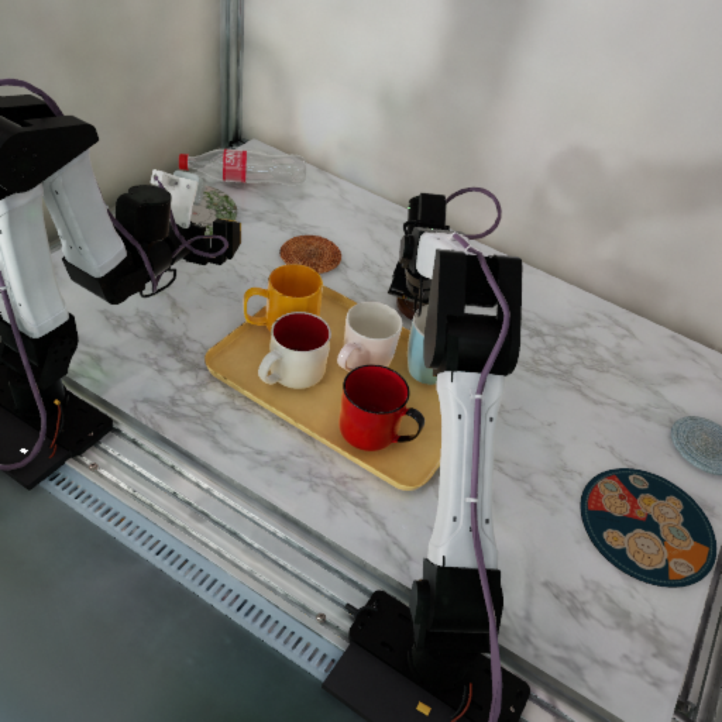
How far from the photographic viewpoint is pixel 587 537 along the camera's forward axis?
37.52 inches

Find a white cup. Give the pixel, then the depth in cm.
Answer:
[310,343], 109.4 cm

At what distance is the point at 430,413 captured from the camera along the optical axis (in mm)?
1063

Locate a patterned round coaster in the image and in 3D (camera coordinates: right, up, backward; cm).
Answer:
(680, 536), at (42.7, -23.5, -97.1)

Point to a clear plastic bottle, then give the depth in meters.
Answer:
(240, 164), 1.385 meters

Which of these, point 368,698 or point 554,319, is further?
point 554,319

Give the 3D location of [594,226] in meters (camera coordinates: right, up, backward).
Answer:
(0.408, 0.236, -1.271)

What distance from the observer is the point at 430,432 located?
3.405ft

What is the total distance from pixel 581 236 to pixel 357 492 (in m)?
0.656

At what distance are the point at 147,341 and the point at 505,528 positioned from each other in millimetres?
587

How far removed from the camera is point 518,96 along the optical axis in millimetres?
1211

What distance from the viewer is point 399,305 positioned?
121.8 cm

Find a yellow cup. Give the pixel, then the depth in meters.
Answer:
[291, 286], 1.135 meters

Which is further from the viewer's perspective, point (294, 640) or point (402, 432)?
point (402, 432)

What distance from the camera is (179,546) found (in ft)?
2.854

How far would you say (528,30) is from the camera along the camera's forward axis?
1142mm

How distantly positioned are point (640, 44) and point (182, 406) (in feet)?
2.789

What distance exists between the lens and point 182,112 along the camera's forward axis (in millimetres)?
1434

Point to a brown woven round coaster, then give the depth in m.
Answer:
(308, 254), 1.289 m

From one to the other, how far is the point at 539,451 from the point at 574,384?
0.542 feet

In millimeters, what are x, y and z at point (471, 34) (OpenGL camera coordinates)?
(182, 536, -1193)

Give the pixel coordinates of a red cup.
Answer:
[377,419]

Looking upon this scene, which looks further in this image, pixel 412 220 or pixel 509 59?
pixel 509 59
